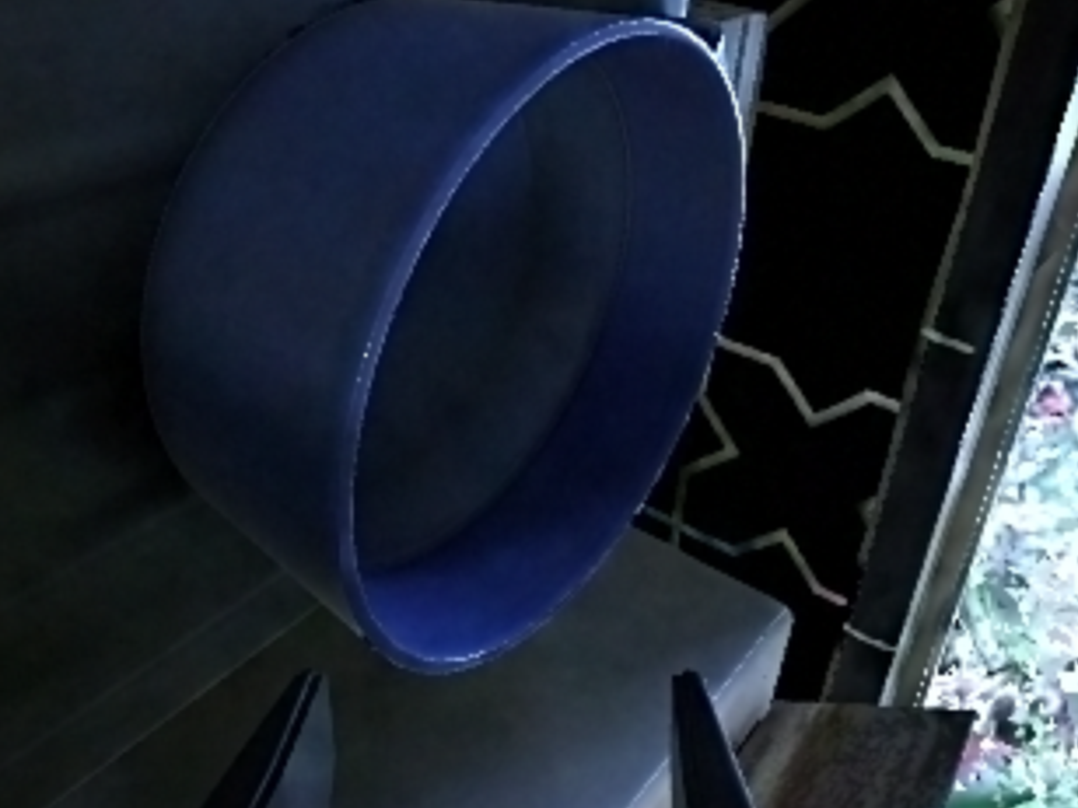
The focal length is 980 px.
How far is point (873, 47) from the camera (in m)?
0.369
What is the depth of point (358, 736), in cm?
28.7
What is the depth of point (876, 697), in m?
0.458
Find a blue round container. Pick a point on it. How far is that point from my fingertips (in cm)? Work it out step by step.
Where the fingertips would meet: pixel (501, 717), depth ~ 10.1 cm
Blue round container: pixel (516, 187), depth ~ 17.0 cm
Forward = object depth - fingertip depth = 17.0 - 10.1 = 6.9 cm
Right of the fingertips ~ -0.5 cm
Down from the fingertips ~ -6.1 cm
Total distance = sqrt(forward**2 + right**2 + down**2) = sqrt(6.9**2 + (-0.5)**2 + (-6.1)**2) = 9.2 cm
